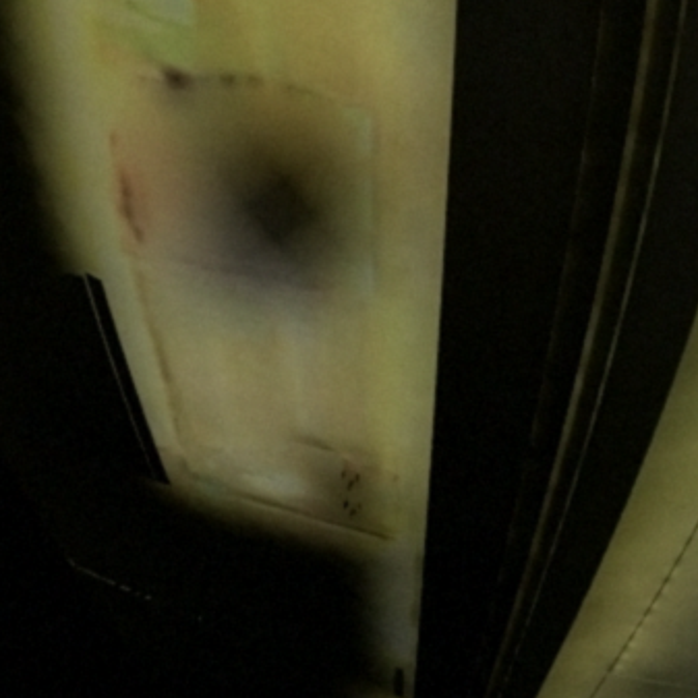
Could you figure out which of the spot at 670,365 and the spot at 512,433 is farther away? Answer in a sentence.
Of the two, the spot at 670,365 and the spot at 512,433, the farther is the spot at 512,433.

Where along the depth axis is the spot at 177,295, counting from the camera? (in mm) Answer in a sentence.
The spot at 177,295 sits 481 millimetres from the camera.

The spot at 233,1: less than 680 millimetres from camera? True or false?
true

How far does the camera sit from the spot at 580,570? (in mm) Answer in a sentence.
The range from the camera to the spot at 580,570 is 372 millimetres.

What's the distance to the spot at 328,446 from the camera position? (in mm) Answer in a sentence.
The range from the camera to the spot at 328,446 is 521 millimetres.

Please report the distance between the lens and the spot at 226,141. (in mm) Answer in a sentence.
From where the picture was taken, the spot at 226,141 is about 384 millimetres away.

Give an estimate of the distance between the spot at 226,141 and the spot at 580,570. (in mm) Answer in a sentence.
Between the spot at 226,141 and the spot at 580,570, the distance is 357 millimetres.

